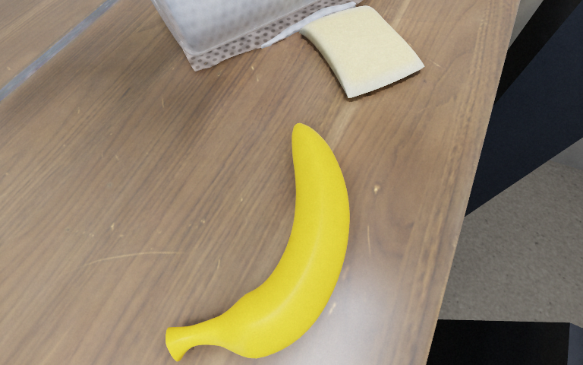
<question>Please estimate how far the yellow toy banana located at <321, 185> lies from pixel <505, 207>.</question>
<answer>Best guess: 122.1 cm.</answer>
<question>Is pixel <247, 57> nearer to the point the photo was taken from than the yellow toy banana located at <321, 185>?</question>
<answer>No</answer>
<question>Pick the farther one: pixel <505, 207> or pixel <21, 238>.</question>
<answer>Pixel <505, 207>, I'd say.</answer>
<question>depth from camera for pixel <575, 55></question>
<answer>It's about 35.0 cm away.</answer>
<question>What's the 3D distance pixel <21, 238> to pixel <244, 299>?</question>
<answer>About 20.0 cm, straight-line.</answer>
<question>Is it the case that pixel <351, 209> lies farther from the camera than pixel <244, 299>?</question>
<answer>Yes</answer>
